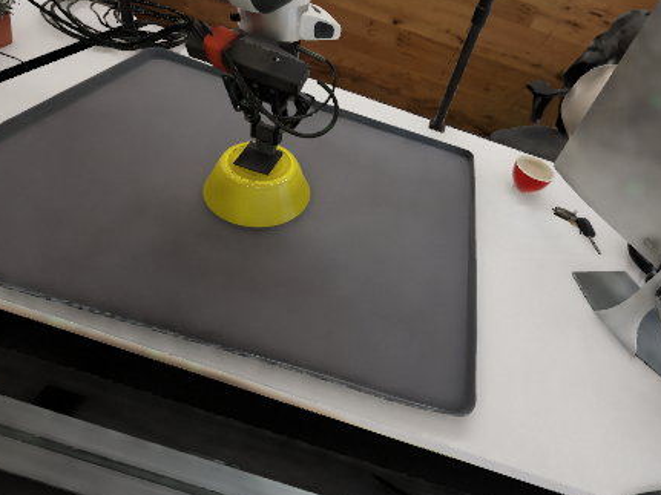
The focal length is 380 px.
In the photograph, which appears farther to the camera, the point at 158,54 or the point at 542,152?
the point at 542,152

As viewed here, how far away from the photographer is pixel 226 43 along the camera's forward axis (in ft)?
1.43

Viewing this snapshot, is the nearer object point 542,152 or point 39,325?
point 39,325

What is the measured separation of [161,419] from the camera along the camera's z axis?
0.74 metres

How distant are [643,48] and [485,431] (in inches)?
24.96

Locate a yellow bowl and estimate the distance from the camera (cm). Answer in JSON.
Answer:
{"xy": [289, 189], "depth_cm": 64.4}

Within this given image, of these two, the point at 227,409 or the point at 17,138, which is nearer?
the point at 17,138

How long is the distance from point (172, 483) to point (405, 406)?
0.994 feet

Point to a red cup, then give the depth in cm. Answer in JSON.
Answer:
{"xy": [528, 180], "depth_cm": 76.8}

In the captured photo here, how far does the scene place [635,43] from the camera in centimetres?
50.6

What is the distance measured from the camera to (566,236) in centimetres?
74.5

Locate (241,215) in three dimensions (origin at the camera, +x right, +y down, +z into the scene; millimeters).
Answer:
(-125, -63, 641)

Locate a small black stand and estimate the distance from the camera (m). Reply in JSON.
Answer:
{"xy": [255, 154], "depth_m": 0.649}

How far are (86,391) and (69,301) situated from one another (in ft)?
0.92

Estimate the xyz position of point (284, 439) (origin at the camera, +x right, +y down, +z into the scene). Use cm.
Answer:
(-5.4, 29.8, 71.3)

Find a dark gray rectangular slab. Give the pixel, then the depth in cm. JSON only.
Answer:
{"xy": [137, 218], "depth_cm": 63.5}

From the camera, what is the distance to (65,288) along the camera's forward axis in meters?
0.56

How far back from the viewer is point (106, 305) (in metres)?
0.55

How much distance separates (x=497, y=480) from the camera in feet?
3.80

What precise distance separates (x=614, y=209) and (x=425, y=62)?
183.5 cm

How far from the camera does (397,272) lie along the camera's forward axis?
0.63m
